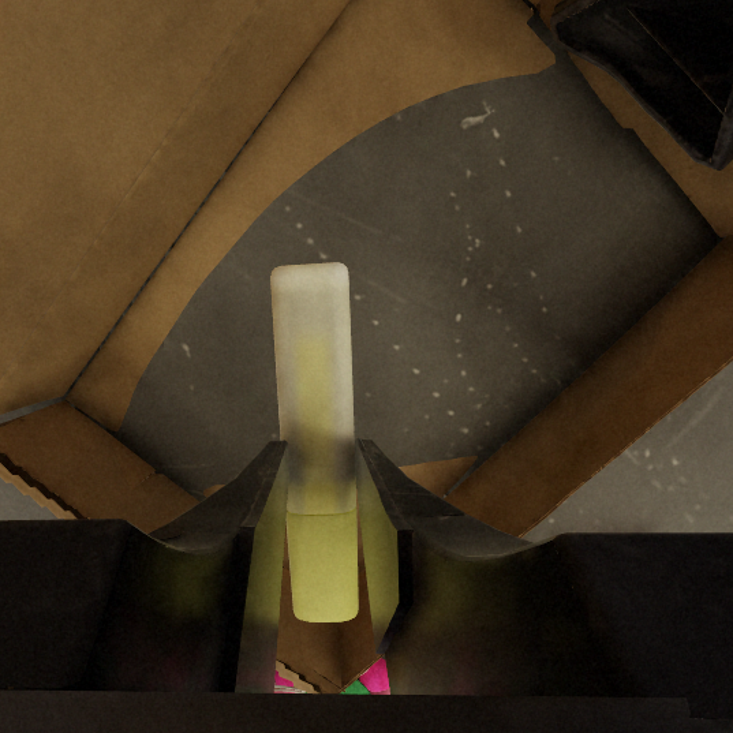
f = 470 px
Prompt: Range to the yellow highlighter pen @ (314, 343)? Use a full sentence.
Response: The depth at the yellow highlighter pen @ (314, 343) is 135 millimeters.

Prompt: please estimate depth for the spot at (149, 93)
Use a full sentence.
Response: Relative to the camera, the spot at (149, 93) sits at a depth of 129 millimeters.

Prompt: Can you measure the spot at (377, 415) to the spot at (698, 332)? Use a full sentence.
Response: Measured point to point, the spot at (377, 415) and the spot at (698, 332) are 128 millimeters apart.

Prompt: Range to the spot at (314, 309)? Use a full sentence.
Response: The photo places the spot at (314, 309) at a depth of 134 millimeters.

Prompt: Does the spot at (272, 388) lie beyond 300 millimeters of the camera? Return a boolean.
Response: False

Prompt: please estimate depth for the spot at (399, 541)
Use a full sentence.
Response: In this image, the depth of the spot at (399, 541) is roughly 78 millimeters.

